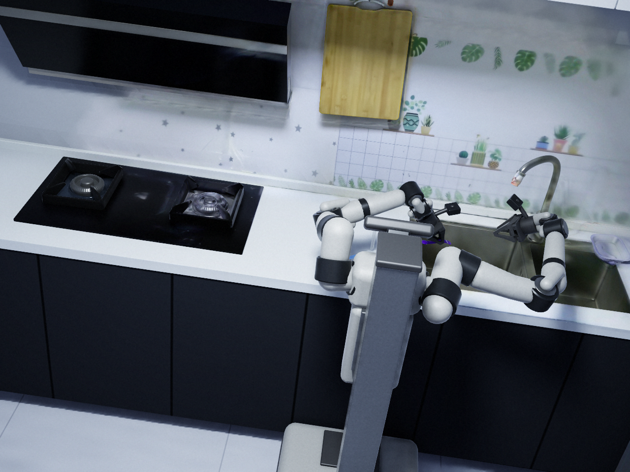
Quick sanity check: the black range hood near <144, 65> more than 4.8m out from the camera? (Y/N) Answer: N
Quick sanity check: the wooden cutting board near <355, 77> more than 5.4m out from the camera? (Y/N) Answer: N
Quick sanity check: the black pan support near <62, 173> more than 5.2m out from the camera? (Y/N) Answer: N
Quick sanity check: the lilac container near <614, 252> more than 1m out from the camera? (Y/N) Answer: Y
